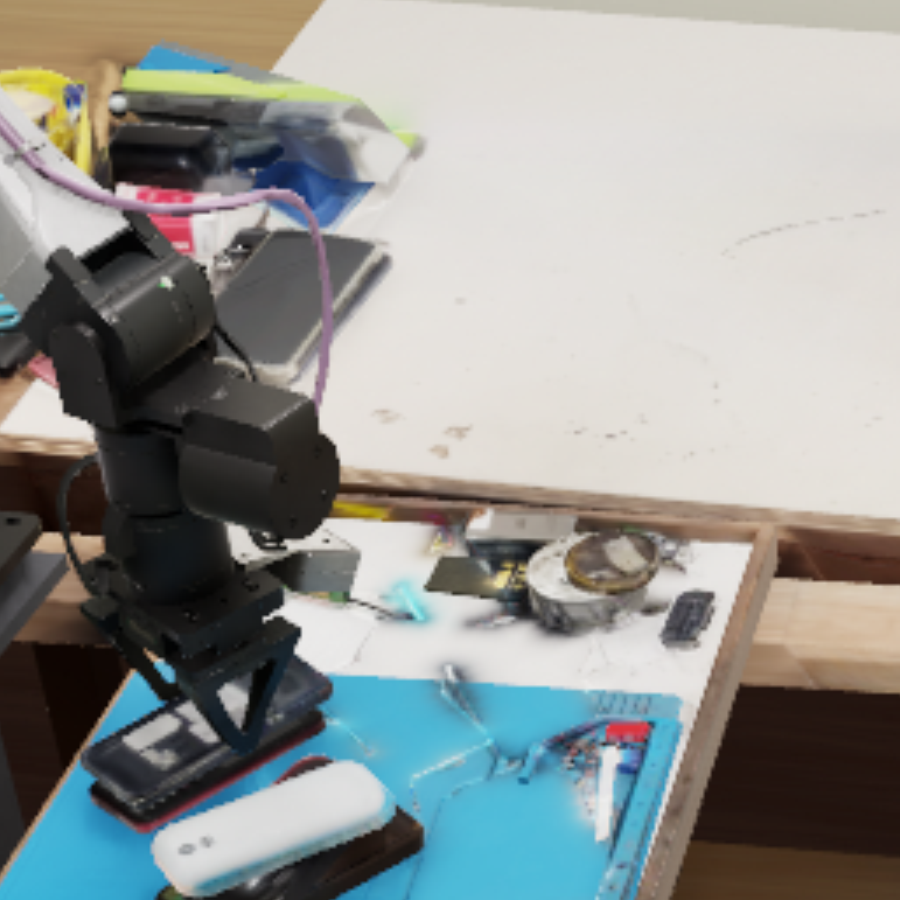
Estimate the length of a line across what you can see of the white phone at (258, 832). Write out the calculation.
Actual size ≈ 11.9 cm
Endpoints: (162, 871), (381, 784)
Apparent size = √((381 − 162)² + (871 − 784)²) = 236 px
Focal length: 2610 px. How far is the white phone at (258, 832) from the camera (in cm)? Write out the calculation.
Depth = focal length × actual size / apparent size = 2610 × 11.9 / 236 = 131.6 cm
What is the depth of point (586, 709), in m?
1.487
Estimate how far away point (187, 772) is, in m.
1.401
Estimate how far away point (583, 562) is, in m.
1.568
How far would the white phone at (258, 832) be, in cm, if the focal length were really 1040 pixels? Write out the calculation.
Depth = focal length × actual size / apparent size = 1040 × 11.9 / 236 = 52.4 cm
